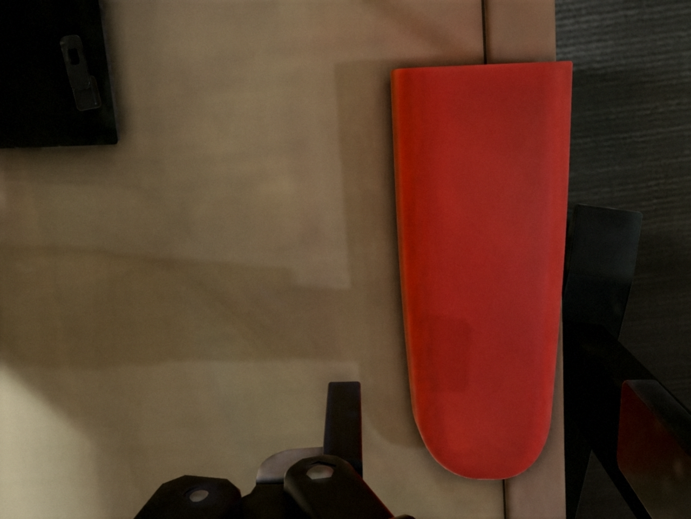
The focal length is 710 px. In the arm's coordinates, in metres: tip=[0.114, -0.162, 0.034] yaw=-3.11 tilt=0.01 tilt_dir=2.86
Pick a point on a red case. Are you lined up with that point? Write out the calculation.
Red case: at (471, 357)
Spot straight below the gripper: (467, 367)
Error right in the image ≈ 0.000 m
Error up in the image ≈ 0.003 m
Image right, in the arm's axes = (cos(yaw), sin(yaw)) = (cos(-3.11), sin(-3.11)) = (-1.000, -0.032)
Image up, in the arm's axes = (-sin(yaw), cos(yaw)) = (0.032, -1.000)
Move = error right * image right + error up * image up = 0.000 * (-1.000, -0.032) + 0.003 * (0.032, -1.000) = (0.000, -0.003) m
Target = tip + move = (0.114, -0.162) + (0.000, -0.003) = (0.114, -0.165) m
Distance to move = sqrt(0.000^2 + (-0.003)^2) = 0.003 m
Lined up (within 0.02 m)? 0.003 < 0.02, so yes
